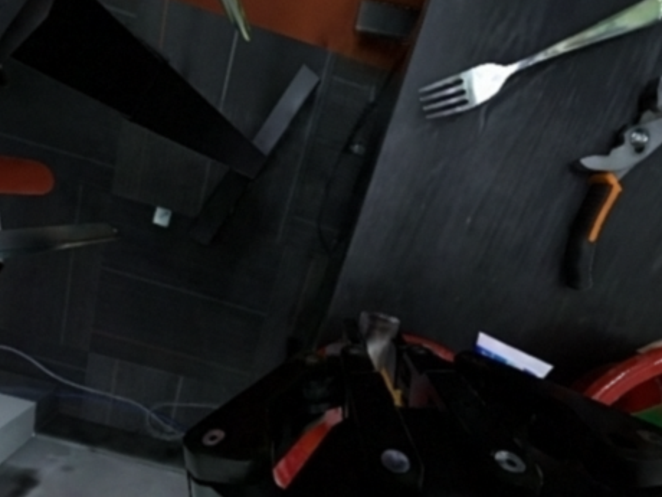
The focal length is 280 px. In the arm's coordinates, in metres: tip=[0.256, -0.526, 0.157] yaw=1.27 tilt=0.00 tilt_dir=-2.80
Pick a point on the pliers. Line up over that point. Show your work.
Pliers: pixel (648, 123)
Spot straight below the gripper: (349, 293)
Error right in the picture ≈ 0.208 m
Error up in the picture ≈ 0.129 m
Picture right, in the arm's axes = (cos(yaw), sin(yaw)) = (cos(1.27), sin(1.27)) = (0.296, 0.955)
Picture up, in the arm's axes = (-sin(yaw), cos(yaw)) = (-0.955, 0.296)
Move = error right × picture right + error up × picture up = 0.208 × (0.296, 0.955) + 0.129 × (-0.955, 0.296) = (-0.062, 0.237) m
Target = tip + move = (0.256, -0.526) + (-0.062, 0.237) = (0.194, -0.289) m
Distance to move = √((-0.062)² + 0.237²) = 0.245 m
Lined up to begin with (within 0.02 m)? 0.245 ≥ 0.02, so no
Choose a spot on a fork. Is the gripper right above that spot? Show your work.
Fork: pixel (632, 18)
Spot straight below the gripper: (349, 293)
Error right in the picture ≈ 0.189 m
Error up in the picture ≈ 0.198 m
Picture right, in the arm's axes = (cos(yaw), sin(yaw)) = (cos(1.27), sin(1.27)) = (0.296, 0.955)
Picture up, in the arm's axes = (-sin(yaw), cos(yaw)) = (-0.955, 0.296)
Move = error right × picture right + error up × picture up = 0.189 × (0.296, 0.955) + 0.198 × (-0.955, 0.296) = (-0.133, 0.239) m
Target = tip + move = (0.256, -0.526) + (-0.133, 0.239) = (0.123, -0.287) m
Distance to move = √((-0.133)² + 0.239²) = 0.274 m
Lined up (within 0.02 m)? 0.274 ≥ 0.02, so no
